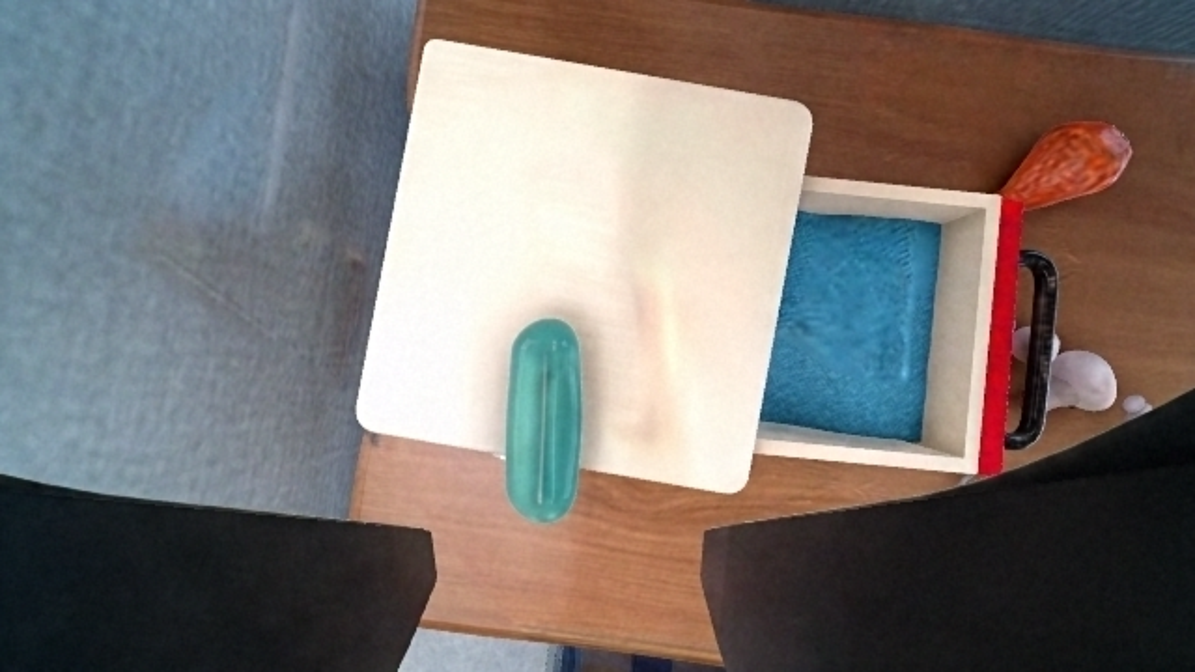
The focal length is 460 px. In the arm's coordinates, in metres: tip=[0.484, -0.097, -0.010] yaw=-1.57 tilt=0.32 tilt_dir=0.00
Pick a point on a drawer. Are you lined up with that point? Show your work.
Drawer: pixel (975, 407)
Spot straight below the gripper: (582, 452)
Gap right in the image ≈ 0.156 m
Gap up in the image ≈ 0.015 m
Image right, in the arm's axes = (cos(yaw), sin(yaw)) = (cos(-1.57), sin(-1.57)) = (0.001, -1.000)
Image up, in the arm's axes = (-sin(yaw), cos(yaw)) = (1.000, 0.001)
Move = gap right × image right + gap up × image up = 0.156 × (0.001, -1.000) + 0.015 × (1.000, 0.001) = (0.015, -0.156) m
Goal = tip + move = (0.484, -0.097) + (0.015, -0.156) = (0.499, -0.253) m
Length of the move = √(0.015² + (-0.156)²) = 0.157 m
Lined up (within 0.02 m)? 0.157 ≥ 0.02, so no
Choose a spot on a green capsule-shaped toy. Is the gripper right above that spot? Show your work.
Green capsule-shaped toy: pixel (555, 379)
Spot straight below the gripper: (582, 452)
Gap right in the image ≈ -0.008 m
Gap up in the image ≈ 0.029 m
Image right, in the arm's axes = (cos(yaw), sin(yaw)) = (cos(-1.57), sin(-1.57)) = (0.001, -1.000)
Image up, in the arm's axes = (-sin(yaw), cos(yaw)) = (1.000, 0.001)
Move = gap right × image right + gap up × image up = -0.008 × (0.001, -1.000) + 0.029 × (1.000, 0.001) = (0.029, 0.008) m
Goal = tip + move = (0.484, -0.097) + (0.029, 0.008) = (0.513, -0.089) m
Length of the move = √(0.029² + 0.008²) = 0.030 m
Lined up (within 0.02 m)? 0.030 ≥ 0.02, so no
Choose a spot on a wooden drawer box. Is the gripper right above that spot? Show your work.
Wooden drawer box: pixel (604, 243)
Spot straight below the gripper: (582, 452)
Gap right in the image ≈ 0.007 m
Gap up in the image ≈ 0.077 m
Image right, in the arm's axes = (cos(yaw), sin(yaw)) = (cos(-1.57), sin(-1.57)) = (0.001, -1.000)
Image up, in the arm's axes = (-sin(yaw), cos(yaw)) = (1.000, 0.001)
Move = gap right × image right + gap up × image up = 0.007 × (0.001, -1.000) + 0.077 × (1.000, 0.001) = (0.077, -0.007) m
Goal = tip + move = (0.484, -0.097) + (0.077, -0.007) = (0.561, -0.104) m
Length of the move = √(0.077² + (-0.007)²) = 0.077 m
Lined up (within 0.02 m)? 0.077 ≥ 0.02, so no
